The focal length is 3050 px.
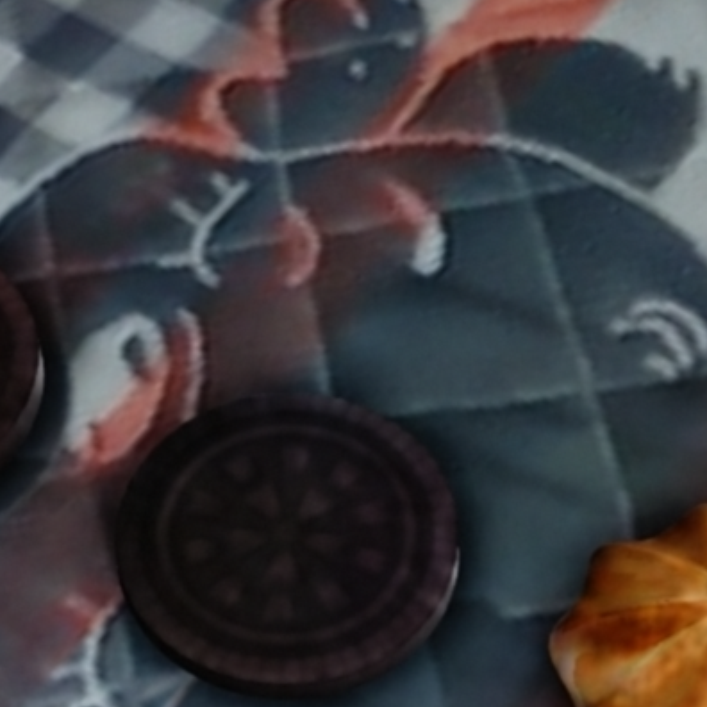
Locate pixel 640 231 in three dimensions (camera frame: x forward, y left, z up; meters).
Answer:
(0.432, -0.040, 0.017)

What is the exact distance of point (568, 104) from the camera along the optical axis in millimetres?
445

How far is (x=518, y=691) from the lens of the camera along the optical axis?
390 mm

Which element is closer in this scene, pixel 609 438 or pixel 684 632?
pixel 684 632

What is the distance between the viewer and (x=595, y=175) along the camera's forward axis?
437 millimetres

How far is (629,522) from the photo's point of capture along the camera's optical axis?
15.91 inches

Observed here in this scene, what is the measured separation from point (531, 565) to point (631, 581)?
0.62 inches

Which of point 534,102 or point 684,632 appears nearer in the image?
point 684,632

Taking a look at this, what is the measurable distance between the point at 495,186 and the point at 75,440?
2.83 inches

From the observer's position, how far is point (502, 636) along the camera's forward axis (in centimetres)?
39.5

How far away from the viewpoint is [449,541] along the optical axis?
0.397 meters

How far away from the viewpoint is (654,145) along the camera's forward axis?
440mm

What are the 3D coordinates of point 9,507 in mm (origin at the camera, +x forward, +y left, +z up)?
(406, 46, -21)

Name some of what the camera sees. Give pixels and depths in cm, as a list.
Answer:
- dark round cookie (304,595): 39.3 cm
- orange flower cookie (665,663): 37.9 cm

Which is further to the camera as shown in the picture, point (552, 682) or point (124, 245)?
point (124, 245)

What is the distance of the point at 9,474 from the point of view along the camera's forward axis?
16.12 inches

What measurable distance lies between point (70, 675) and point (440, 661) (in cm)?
4.8
